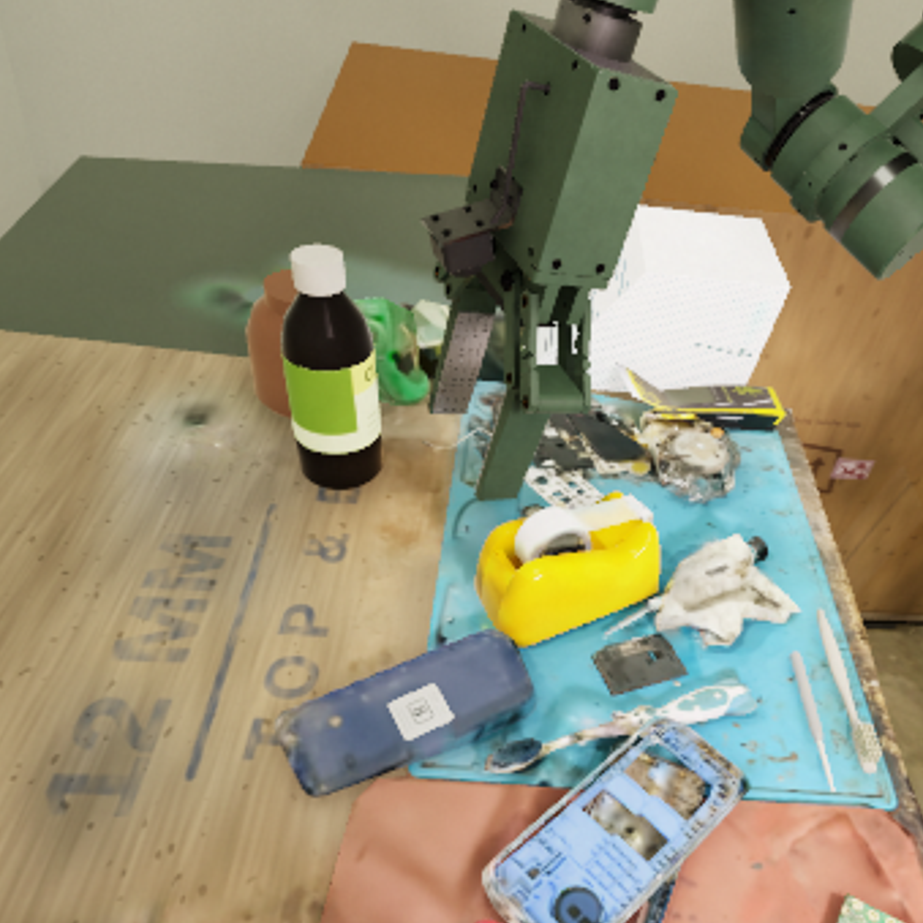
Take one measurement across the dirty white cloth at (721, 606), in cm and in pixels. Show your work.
Physical size ≈ 5.8 cm
Opposite edges: (696, 553), (735, 636)
Apparent size = sqrt((735 - 696)^2 + (636 - 553)^2) = 92 px
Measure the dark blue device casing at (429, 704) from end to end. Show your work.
Physical size ≈ 12.5 cm
Opposite edges: (289, 761), (524, 667)
Apparent size = sqrt((524 - 289)^2 + (761 - 667)^2) = 253 px
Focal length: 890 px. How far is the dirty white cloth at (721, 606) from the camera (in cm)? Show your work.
Distance from the camera = focal length * physical size / apparent size = 890 * 5.8 / 92 = 56.1 cm
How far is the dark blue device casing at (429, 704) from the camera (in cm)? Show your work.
Distance from the camera = focal length * physical size / apparent size = 890 * 12.5 / 253 = 44.0 cm
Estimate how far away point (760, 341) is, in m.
0.697
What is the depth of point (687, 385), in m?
0.723
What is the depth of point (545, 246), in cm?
38.3
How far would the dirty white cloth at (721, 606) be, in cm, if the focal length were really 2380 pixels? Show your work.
Distance from the camera = focal length * physical size / apparent size = 2380 * 5.8 / 92 = 150.0 cm
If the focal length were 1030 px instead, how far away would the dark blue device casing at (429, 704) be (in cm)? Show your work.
Distance from the camera = focal length * physical size / apparent size = 1030 * 12.5 / 253 = 50.9 cm
